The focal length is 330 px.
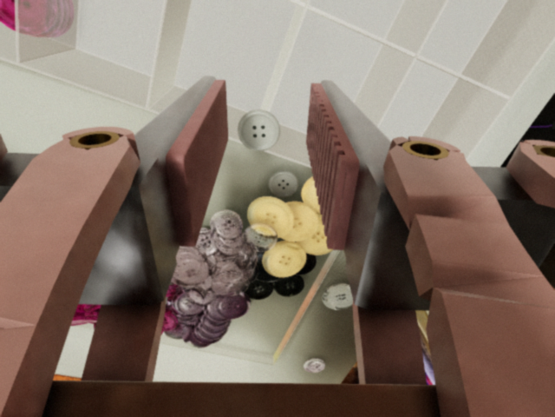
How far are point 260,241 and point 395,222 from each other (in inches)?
6.56

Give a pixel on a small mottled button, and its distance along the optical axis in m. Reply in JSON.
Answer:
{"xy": [317, 367], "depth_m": 0.305}

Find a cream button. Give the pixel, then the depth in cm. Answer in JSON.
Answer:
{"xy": [257, 209], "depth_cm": 20.3}

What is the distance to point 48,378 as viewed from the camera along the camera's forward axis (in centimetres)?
2.1

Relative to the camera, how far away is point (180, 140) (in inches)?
2.38

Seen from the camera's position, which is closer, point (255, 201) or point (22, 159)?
point (22, 159)

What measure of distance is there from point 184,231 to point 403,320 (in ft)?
0.136

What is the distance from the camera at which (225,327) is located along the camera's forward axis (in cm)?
25.6

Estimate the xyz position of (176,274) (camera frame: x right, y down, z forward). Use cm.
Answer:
(-6.7, 4.3, 22.0)

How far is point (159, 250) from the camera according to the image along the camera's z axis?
0.053 metres

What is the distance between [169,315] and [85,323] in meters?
0.064

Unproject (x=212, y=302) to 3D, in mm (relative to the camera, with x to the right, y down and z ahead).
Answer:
(-48, 68, 243)

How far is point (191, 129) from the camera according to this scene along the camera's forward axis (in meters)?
0.065

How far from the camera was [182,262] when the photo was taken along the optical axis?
0.218 m

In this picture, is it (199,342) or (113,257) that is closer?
(113,257)

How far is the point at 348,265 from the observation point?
2.42 inches

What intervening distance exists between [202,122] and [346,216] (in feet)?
0.115

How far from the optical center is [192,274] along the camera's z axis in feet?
0.727

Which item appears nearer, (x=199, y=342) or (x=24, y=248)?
(x=24, y=248)
